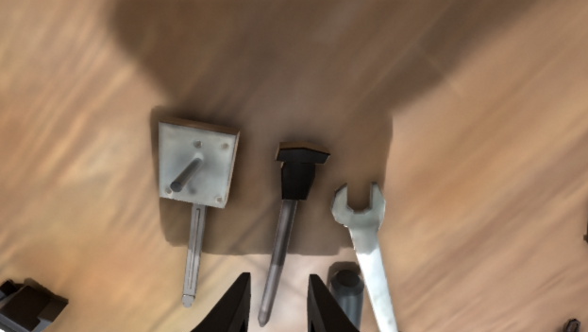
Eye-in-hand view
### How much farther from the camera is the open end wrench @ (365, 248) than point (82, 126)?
22 mm

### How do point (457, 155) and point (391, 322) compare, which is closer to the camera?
point (457, 155)

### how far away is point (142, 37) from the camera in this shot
112 mm

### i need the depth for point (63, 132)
124 mm

